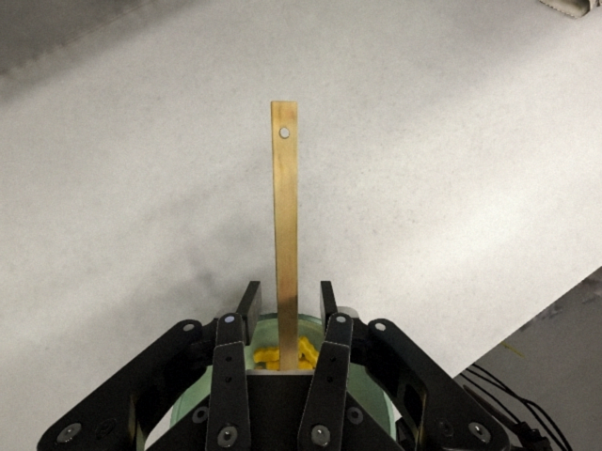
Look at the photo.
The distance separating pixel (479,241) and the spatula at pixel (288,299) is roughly 25.3 centimeters.
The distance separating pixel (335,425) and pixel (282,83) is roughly 34.9 centimeters.
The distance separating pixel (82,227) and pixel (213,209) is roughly 15.7 centimeters.
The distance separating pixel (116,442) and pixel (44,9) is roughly 46.5 centimeters.
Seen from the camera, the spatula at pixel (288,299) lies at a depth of 16.4 centimeters.
